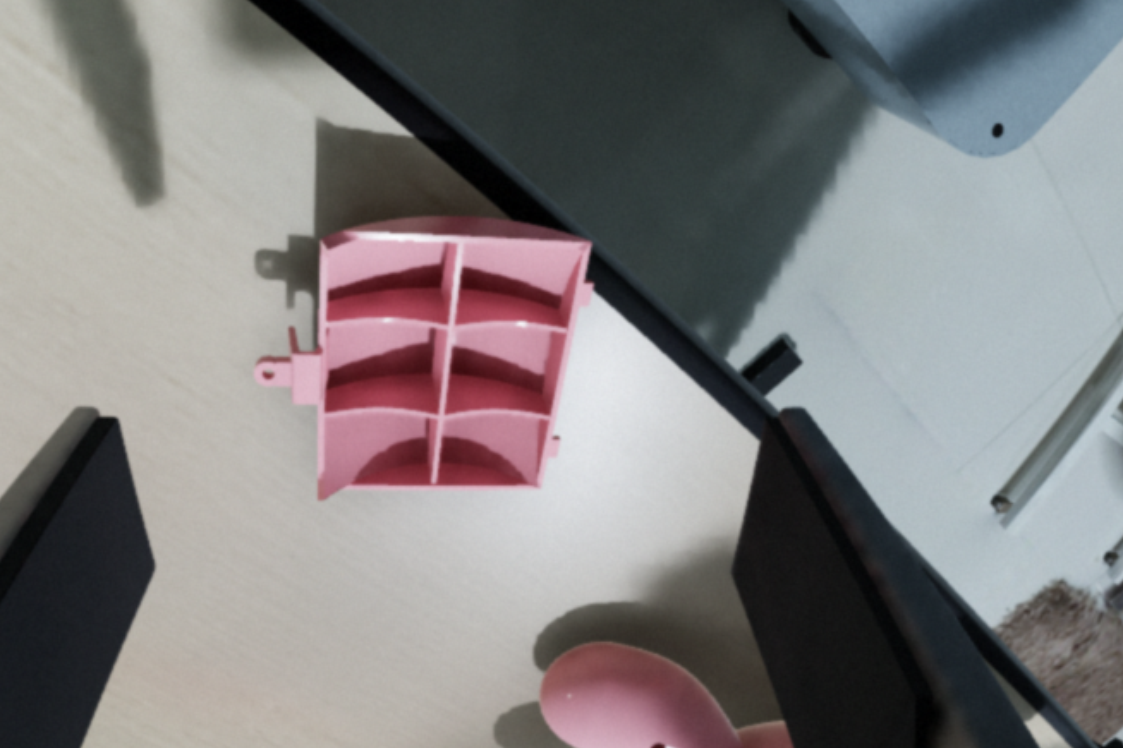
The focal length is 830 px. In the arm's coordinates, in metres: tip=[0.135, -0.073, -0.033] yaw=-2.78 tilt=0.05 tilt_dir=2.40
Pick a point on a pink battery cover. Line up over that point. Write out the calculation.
Pink battery cover: at (387, 385)
Spot straight below the gripper: (438, 314)
Error right in the image ≈ -0.012 m
Error up in the image ≈ -0.014 m
Image right, in the arm's axes = (cos(yaw), sin(yaw)) = (cos(-2.78), sin(-2.78)) = (-0.935, -0.354)
Image up, in the arm's axes = (-sin(yaw), cos(yaw)) = (0.354, -0.935)
Move = error right × image right + error up × image up = -0.012 × (-0.935, -0.354) + (-0.014) × (0.354, -0.935) = (0.006, 0.017) m
Goal = tip + move = (0.135, -0.073) + (0.006, 0.017) = (0.141, -0.056) m
Length of the move = √(0.006² + 0.017²) = 0.018 m
Lined up to begin with (within 0.02 m)? 0.018 < 0.02, so yes
